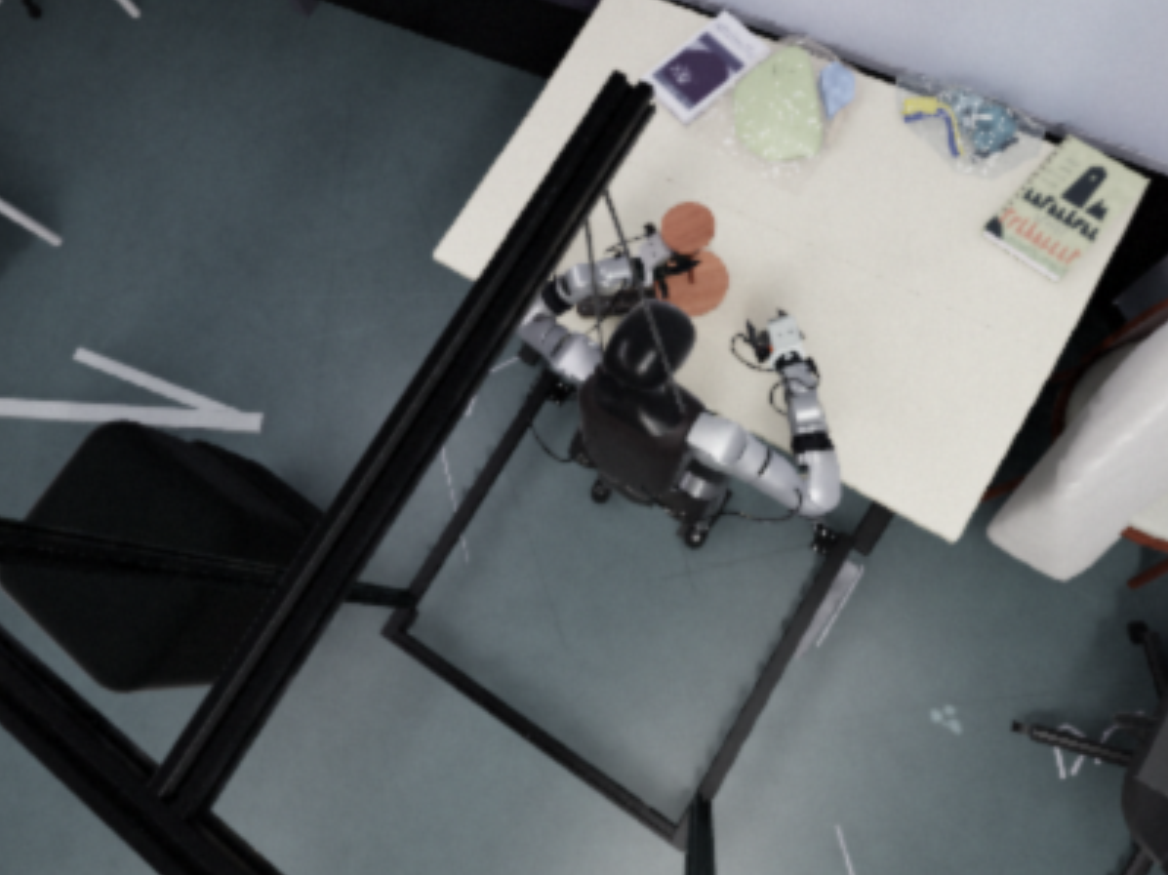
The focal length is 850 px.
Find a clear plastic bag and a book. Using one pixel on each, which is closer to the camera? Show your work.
Clear plastic bag: at (1014, 139), depth: about 164.9 cm
Book: at (680, 95), depth: about 185.7 cm
Depths: 164.9 < 185.7
Answer: clear plastic bag
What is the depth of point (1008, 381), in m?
1.580
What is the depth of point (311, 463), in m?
2.680
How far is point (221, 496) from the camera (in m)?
1.873
